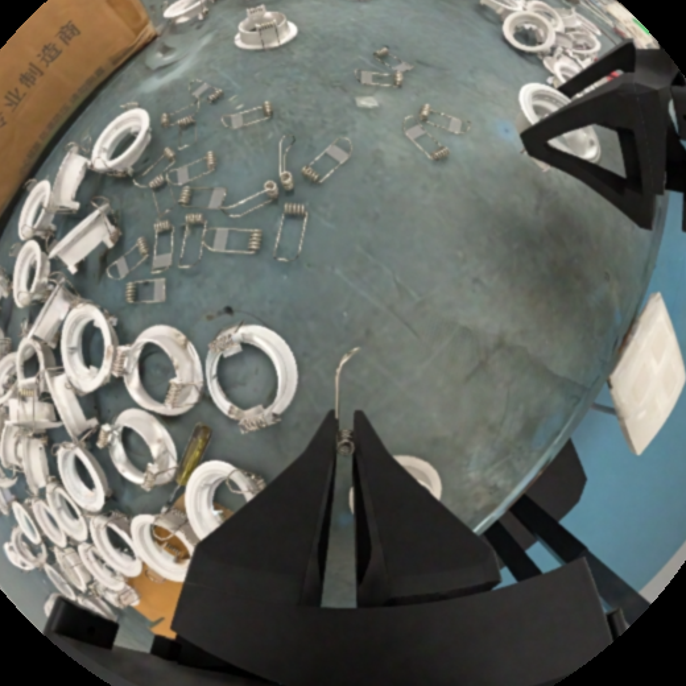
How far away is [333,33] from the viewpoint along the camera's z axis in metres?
0.17

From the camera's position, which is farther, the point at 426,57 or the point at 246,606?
the point at 426,57

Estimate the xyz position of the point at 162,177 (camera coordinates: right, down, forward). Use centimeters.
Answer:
(-13.7, -12.3, 16.9)

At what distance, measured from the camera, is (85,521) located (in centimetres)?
15.3

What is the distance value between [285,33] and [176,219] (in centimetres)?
21.2

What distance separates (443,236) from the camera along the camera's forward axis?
6.80 inches

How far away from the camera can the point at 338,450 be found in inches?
4.01

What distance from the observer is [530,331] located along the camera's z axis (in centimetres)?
17.4

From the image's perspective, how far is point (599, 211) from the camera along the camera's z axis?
171mm

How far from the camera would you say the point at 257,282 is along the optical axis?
0.570ft

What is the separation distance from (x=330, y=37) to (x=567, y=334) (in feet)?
1.08

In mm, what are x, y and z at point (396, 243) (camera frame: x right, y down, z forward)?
(33, -61, 173)

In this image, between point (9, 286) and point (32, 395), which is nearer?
point (32, 395)

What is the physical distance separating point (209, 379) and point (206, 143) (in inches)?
6.91

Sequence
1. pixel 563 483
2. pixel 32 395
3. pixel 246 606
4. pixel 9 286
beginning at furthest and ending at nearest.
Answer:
pixel 563 483, pixel 9 286, pixel 32 395, pixel 246 606

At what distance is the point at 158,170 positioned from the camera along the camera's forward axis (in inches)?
6.74

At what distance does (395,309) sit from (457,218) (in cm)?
7.6
